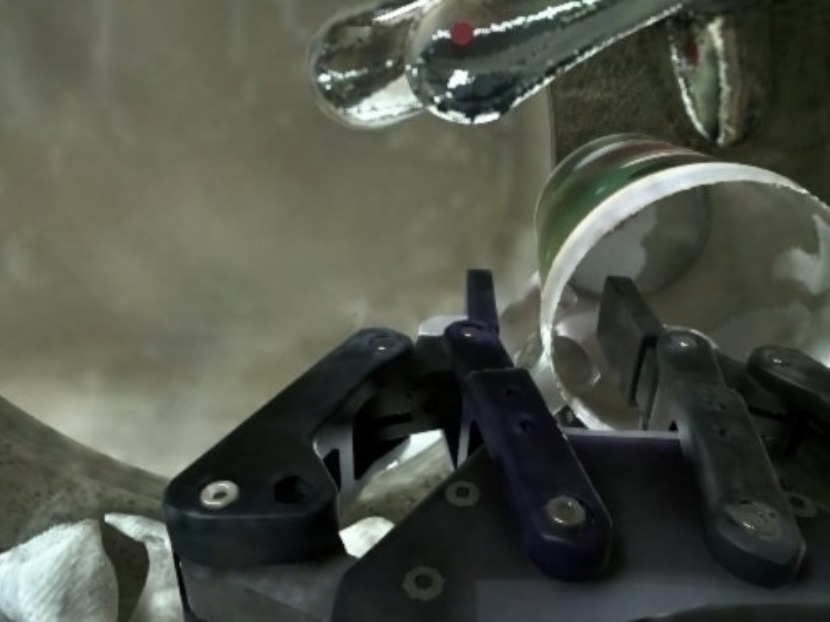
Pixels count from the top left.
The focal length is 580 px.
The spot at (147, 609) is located 30.0 cm from the end effector's fingertips.
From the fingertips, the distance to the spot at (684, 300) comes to 10.0 cm.
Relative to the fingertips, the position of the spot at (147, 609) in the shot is lower.
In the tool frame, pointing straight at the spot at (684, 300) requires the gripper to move down.
